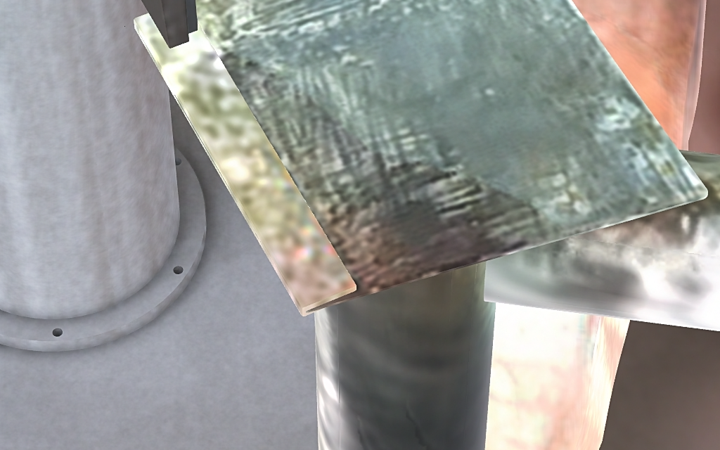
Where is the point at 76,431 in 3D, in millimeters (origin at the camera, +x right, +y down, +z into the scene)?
(-178, 130, 1535)

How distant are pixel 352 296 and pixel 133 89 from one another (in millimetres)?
976

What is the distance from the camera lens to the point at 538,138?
0.498m

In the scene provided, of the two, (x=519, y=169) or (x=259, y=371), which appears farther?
(x=259, y=371)

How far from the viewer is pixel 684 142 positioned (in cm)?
109.5

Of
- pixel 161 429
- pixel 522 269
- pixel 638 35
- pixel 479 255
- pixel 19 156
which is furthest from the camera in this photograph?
pixel 161 429

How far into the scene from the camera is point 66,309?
1.563 meters

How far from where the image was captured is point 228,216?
163.6 centimetres

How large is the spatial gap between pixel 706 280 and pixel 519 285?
0.040m

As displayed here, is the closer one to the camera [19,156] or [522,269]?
[522,269]

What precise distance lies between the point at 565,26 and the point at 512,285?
0.184 feet

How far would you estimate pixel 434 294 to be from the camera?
535 mm

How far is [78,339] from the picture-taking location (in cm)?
156.3

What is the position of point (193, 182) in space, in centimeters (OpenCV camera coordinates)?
(-11.1, -2.8, 163.7)

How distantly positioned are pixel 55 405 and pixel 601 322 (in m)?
0.618

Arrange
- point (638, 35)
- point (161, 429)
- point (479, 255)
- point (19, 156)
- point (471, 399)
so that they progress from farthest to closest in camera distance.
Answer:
point (161, 429)
point (19, 156)
point (638, 35)
point (471, 399)
point (479, 255)

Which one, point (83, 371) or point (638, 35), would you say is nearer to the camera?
point (638, 35)

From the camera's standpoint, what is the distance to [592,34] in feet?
1.690

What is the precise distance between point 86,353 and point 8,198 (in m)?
0.145

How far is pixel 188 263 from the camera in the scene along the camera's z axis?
1.598 metres

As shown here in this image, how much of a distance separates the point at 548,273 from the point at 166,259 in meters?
1.094

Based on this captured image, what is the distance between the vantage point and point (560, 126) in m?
0.500

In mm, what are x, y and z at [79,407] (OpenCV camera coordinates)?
(-177, 115, 1546)
